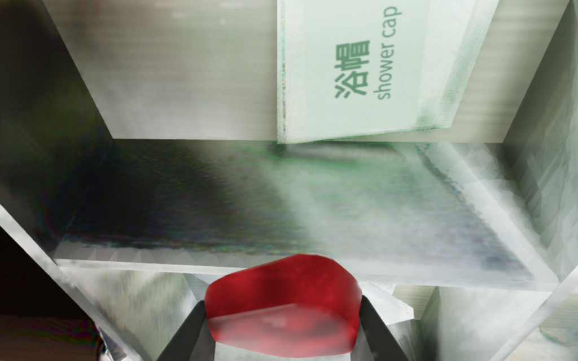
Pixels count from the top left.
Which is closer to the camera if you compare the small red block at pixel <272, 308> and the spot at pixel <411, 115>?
The small red block at pixel <272, 308>
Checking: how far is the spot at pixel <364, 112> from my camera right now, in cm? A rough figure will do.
20 centimetres
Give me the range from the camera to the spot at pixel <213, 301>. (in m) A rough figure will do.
0.10 metres
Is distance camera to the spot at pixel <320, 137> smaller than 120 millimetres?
No
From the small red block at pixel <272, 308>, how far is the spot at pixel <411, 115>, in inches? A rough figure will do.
5 inches
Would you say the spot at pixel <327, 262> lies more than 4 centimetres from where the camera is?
Yes
